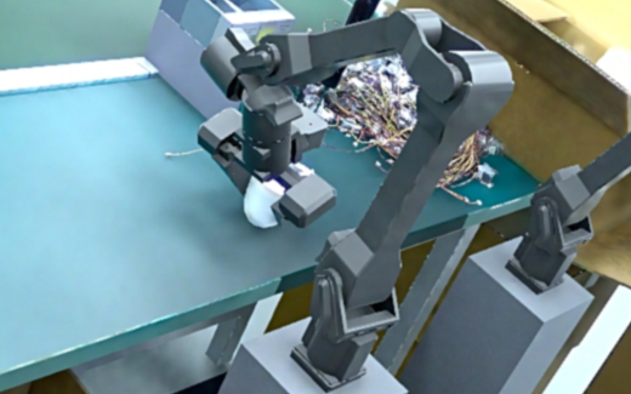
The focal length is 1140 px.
camera to the spot at (448, 312) distance pls
Round it.
5 ft
I'd like the distance from the camera to the spot at (185, 92). Round it.
5 ft
How far does the camera sit from the spot at (374, 189)? Round it.
5 ft
How far is the spot at (535, 87) to the spot at (185, 92)? Round it.
2 ft
Ranking the spot at (346, 392) and the spot at (573, 158) by distance from the camera, which comes out farther?
The spot at (573, 158)
I'm trying to figure out how much farther back the spot at (535, 87) is than the spot at (0, 333). Any idea? Round it.
2 ft
Based on this photo, what's the distance between the spot at (0, 333) and the spot at (374, 189)? Round it.
2 ft
